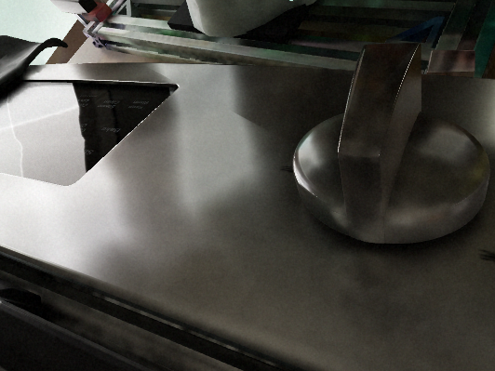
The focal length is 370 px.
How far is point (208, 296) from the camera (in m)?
0.094
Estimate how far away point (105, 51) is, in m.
0.559
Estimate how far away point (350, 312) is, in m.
0.082
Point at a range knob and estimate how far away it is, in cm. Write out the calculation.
Location: (394, 153)
Edges: (347, 98), (432, 239)
Apparent span = sqrt((432 - 347)^2 + (239 - 98)^2) = 165 px
Real span ≈ 3.9 cm
Distance from the camera = focal length * real span / apparent span = 370 * 3.9 / 165 = 8.7 cm
